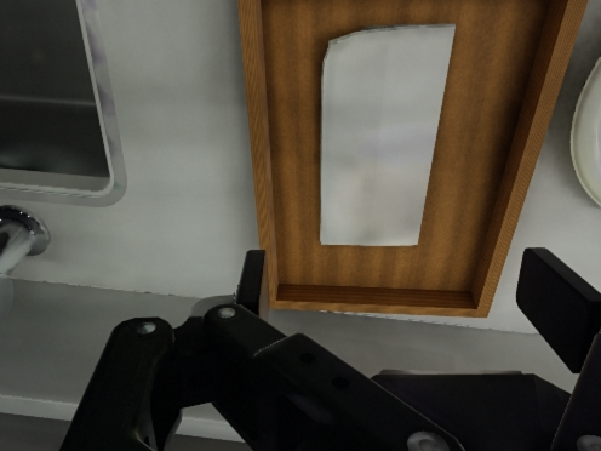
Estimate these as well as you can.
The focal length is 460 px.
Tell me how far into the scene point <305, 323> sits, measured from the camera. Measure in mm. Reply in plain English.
I'd estimate 344 mm.
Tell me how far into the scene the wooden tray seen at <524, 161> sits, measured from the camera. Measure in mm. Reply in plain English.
I'd estimate 245 mm.
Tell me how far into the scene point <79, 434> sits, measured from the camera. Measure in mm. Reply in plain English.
I'd estimate 77 mm.
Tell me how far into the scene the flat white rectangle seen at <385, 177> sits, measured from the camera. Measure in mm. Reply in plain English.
I'd estimate 270 mm.
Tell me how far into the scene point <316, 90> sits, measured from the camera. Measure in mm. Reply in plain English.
I'd estimate 246 mm.
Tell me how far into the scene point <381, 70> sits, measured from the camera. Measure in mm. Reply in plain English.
I'd estimate 233 mm.
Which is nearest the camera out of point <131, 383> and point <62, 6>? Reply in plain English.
Point <131, 383> sits closer.
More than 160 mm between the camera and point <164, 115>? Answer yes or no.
yes
